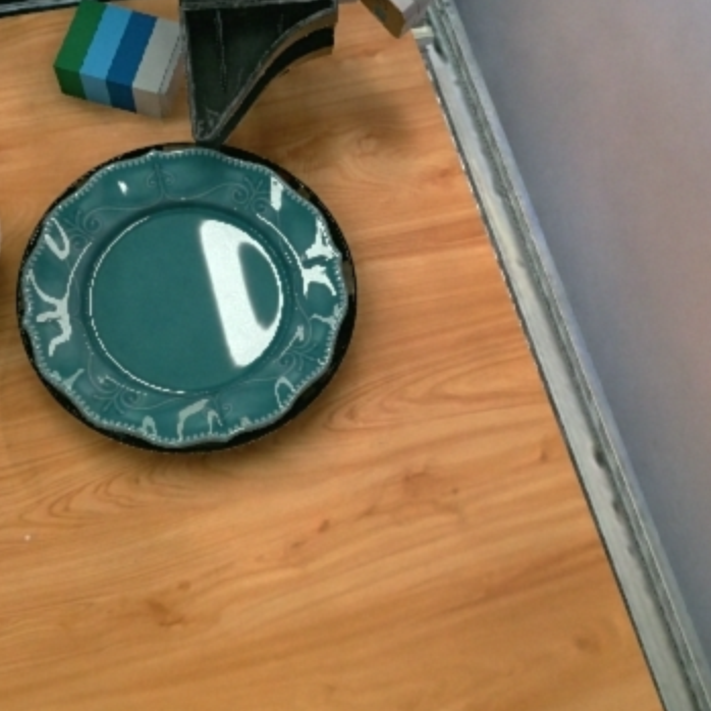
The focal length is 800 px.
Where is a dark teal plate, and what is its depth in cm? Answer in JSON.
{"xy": [159, 249], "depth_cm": 54.2}
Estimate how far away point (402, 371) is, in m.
0.56
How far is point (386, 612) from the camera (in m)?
0.51
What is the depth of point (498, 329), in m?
0.57
